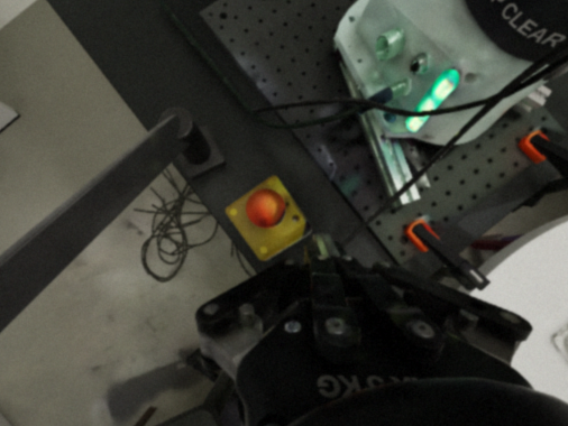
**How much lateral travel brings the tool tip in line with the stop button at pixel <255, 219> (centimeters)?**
About 5.4 centimeters left.

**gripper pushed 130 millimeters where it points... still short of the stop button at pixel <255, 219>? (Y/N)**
N

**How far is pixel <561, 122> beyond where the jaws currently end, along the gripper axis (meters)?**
I'd say 0.216 meters.

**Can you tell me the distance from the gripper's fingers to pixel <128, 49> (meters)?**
Roughly 0.407 meters.

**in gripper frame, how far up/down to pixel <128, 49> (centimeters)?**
You'd move 20.0 centimeters up.

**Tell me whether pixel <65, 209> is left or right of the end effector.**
I'd say left.

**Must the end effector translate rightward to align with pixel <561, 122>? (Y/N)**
Y

